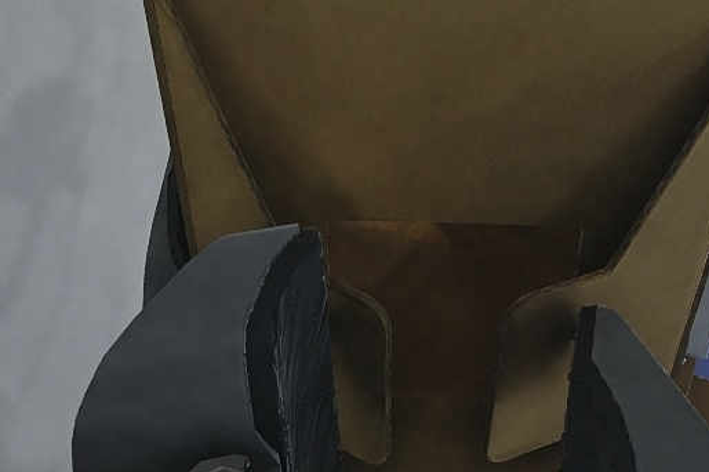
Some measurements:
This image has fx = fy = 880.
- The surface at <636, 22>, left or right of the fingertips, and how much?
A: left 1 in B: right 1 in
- B
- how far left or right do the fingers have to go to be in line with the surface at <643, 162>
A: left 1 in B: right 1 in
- B
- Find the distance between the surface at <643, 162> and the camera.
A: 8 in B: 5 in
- B
